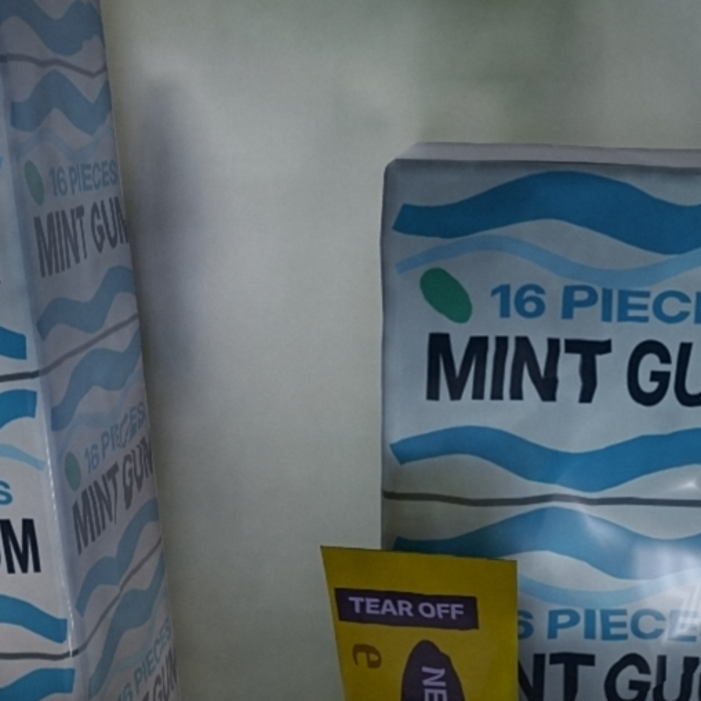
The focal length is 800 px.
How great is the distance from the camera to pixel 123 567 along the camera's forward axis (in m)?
0.191

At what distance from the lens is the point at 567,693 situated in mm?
142

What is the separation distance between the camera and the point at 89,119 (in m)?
0.171

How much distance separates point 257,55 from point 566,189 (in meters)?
0.089

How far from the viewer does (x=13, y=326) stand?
0.154 metres

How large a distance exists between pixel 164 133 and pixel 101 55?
0.066ft

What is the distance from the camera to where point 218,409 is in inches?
7.95

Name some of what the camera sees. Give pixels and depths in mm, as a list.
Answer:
- yellow packet (453, 640): 128 mm

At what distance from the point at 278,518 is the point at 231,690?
49 millimetres

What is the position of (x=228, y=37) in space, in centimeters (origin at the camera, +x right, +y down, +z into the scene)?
(-2.6, -6.9, 17.5)

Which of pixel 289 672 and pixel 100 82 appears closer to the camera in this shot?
pixel 100 82

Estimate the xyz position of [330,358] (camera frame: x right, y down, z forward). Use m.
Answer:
(-0.004, 0.001, 0.194)

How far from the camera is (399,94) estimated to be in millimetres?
173

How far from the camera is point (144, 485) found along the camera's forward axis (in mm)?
201

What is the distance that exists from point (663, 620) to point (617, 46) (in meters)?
0.115

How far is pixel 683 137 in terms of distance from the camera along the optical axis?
16.7cm
